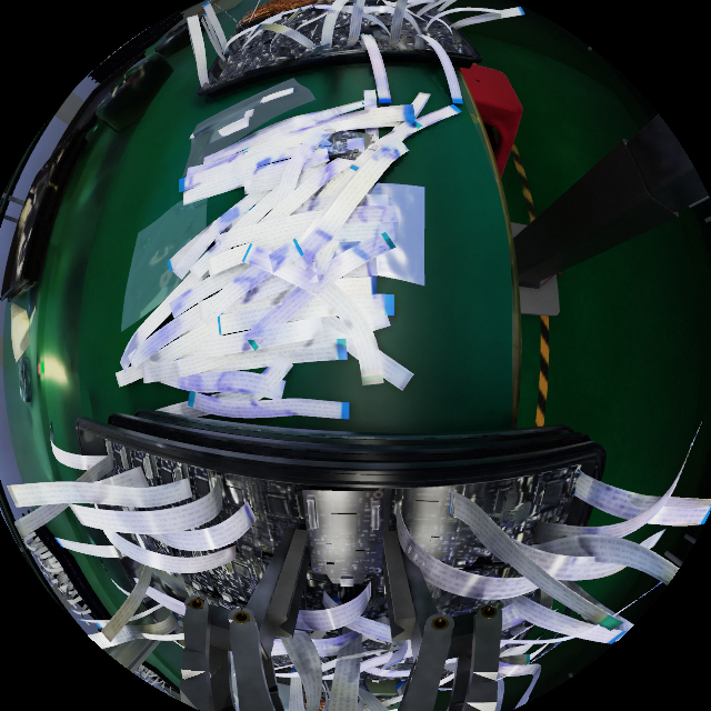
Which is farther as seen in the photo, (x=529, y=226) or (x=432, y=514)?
(x=529, y=226)

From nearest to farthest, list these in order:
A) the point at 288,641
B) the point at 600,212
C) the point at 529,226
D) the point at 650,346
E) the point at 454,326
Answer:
1. the point at 288,641
2. the point at 454,326
3. the point at 600,212
4. the point at 529,226
5. the point at 650,346

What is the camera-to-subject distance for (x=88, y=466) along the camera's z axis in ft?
0.439

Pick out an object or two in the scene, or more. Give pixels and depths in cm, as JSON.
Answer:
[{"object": "black tray", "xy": [228, 87], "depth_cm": 21.6}, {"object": "circuit board", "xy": [337, 526], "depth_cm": 11.9}]

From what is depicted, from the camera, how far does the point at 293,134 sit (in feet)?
0.703

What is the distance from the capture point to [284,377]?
22.1cm

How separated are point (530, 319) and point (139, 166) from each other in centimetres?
135.1

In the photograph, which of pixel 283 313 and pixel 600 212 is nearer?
pixel 283 313

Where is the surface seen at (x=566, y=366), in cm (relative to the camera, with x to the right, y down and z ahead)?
(98.8, 5.0, 98.3)

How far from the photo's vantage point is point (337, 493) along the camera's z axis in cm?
12.0

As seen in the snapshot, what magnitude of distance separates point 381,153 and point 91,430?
0.351 metres

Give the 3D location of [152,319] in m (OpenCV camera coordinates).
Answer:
(-0.209, -0.037, 0.218)

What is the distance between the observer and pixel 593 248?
50.1cm

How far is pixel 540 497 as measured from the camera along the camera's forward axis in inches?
4.66

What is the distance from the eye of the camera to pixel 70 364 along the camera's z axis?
0.282 metres

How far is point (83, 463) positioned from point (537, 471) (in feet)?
1.097

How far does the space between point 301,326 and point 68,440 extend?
0.567 m

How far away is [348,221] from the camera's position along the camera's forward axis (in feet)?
0.678
